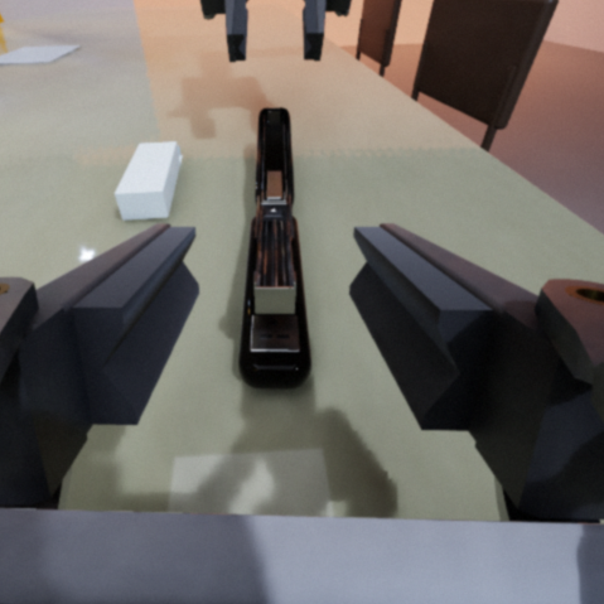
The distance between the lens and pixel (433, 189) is 253 mm.
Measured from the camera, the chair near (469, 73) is 891 mm away.
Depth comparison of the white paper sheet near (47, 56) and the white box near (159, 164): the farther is the white paper sheet.
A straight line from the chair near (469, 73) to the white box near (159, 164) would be 1006 mm long.
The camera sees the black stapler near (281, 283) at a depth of 139 mm.
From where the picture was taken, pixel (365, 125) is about 343 mm away.
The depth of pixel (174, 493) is 112 mm.
